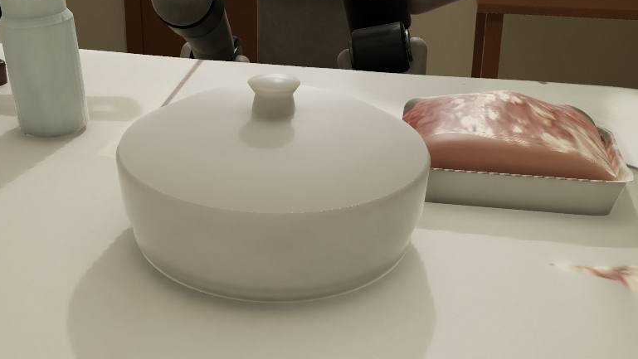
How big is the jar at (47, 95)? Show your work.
Actual span ~ 8.1 cm
Edge pixels: (36, 21), (54, 137)
Span in the image = sqrt((54 - 36)**2 + (137 - 21)**2) = 117 px
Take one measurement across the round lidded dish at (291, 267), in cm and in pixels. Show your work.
Actual span ~ 14.2 cm
Edge pixels: (130, 221), (414, 227)
Span in the image = sqrt((414 - 130)**2 + (227 - 221)**2) = 284 px
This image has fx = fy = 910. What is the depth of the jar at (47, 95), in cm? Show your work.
Depth = focal length * actual span / span in the image = 910 * 8.1 / 117 = 63.0 cm
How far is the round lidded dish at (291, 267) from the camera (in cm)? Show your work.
Depth = focal length * actual span / span in the image = 910 * 14.2 / 284 = 45.5 cm
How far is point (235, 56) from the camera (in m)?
1.47
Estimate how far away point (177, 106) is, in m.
0.50
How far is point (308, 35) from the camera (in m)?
1.25
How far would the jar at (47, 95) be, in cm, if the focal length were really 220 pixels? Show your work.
Depth = focal length * actual span / span in the image = 220 * 8.1 / 117 = 15.2 cm
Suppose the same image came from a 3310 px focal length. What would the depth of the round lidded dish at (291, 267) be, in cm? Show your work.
Depth = focal length * actual span / span in the image = 3310 * 14.2 / 284 = 165.5 cm
